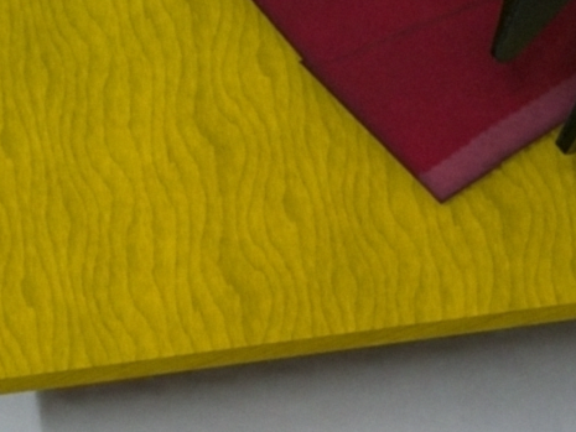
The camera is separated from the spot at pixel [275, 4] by 46.0 inches.
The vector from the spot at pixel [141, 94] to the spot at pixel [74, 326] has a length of 4.0 inches.
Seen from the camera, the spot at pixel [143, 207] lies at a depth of 45.0 inches.
